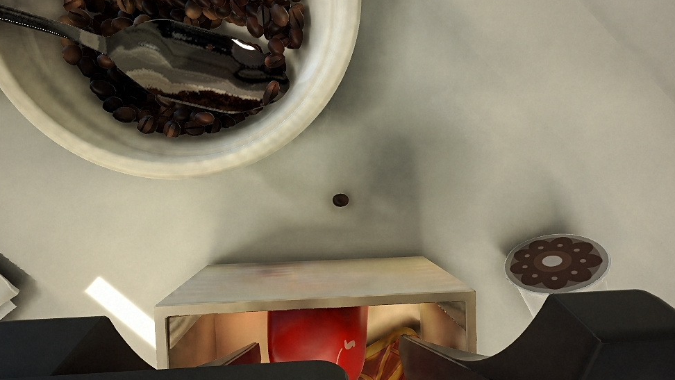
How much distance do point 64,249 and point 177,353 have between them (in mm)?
106

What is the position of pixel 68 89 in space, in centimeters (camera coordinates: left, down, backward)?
(11.9, -4.4, -14.0)

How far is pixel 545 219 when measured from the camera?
0.201m

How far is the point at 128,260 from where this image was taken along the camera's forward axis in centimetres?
18.1

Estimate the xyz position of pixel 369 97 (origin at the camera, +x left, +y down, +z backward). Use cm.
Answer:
(-1.9, -5.6, -19.1)

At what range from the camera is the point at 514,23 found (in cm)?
19.7

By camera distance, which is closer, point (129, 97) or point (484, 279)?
point (129, 97)

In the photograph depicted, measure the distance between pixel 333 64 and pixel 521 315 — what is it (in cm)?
19.3

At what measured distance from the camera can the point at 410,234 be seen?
19.4 centimetres

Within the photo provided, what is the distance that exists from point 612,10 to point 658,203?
5.01 inches

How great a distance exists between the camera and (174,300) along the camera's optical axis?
12.7 centimetres

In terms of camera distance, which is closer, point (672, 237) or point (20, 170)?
point (20, 170)

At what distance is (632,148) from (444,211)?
13.3 centimetres

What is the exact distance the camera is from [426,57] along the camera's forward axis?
193mm

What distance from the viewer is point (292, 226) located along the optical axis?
0.618 ft

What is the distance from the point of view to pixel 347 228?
0.191 meters

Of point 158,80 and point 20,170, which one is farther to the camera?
point 20,170
